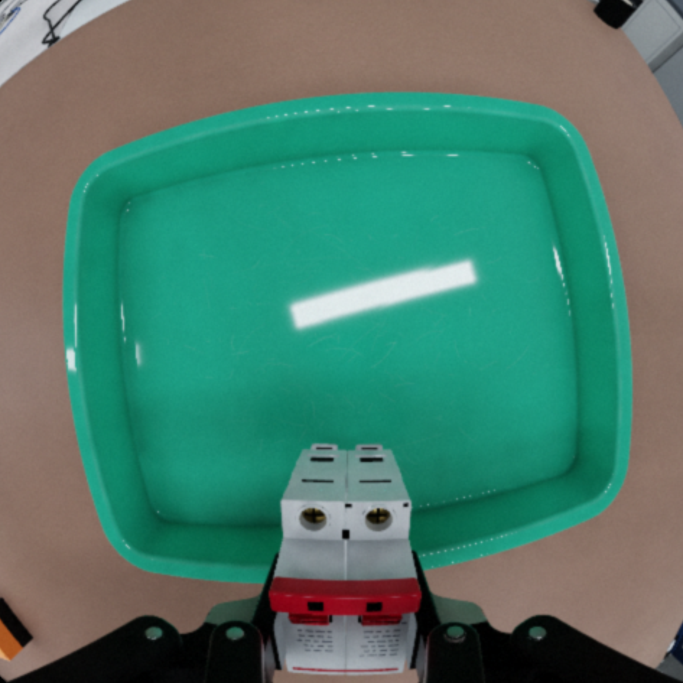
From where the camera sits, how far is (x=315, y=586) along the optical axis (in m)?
0.062

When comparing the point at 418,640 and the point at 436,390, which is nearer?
the point at 418,640

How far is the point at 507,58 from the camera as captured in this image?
0.185 meters

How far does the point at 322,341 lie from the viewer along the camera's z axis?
182 millimetres

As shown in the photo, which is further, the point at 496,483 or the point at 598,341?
the point at 496,483

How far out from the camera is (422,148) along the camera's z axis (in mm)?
180

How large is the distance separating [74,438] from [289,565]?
0.719 ft

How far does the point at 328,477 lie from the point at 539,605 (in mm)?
259

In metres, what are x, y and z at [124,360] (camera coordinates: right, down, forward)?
(-0.139, 0.012, 0.183)

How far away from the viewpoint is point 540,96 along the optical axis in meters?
0.185

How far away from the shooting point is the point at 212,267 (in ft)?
0.600

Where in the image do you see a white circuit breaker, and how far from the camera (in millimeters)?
(340,514), 83 millimeters

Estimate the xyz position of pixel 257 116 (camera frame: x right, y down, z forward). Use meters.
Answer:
(-0.046, -0.121, 0.148)

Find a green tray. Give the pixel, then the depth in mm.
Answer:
[435,302], 182 mm

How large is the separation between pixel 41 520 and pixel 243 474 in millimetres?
235

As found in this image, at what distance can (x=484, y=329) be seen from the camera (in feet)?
0.595

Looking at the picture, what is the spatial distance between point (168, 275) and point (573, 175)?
0.853 ft

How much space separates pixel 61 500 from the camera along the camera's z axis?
0.186m
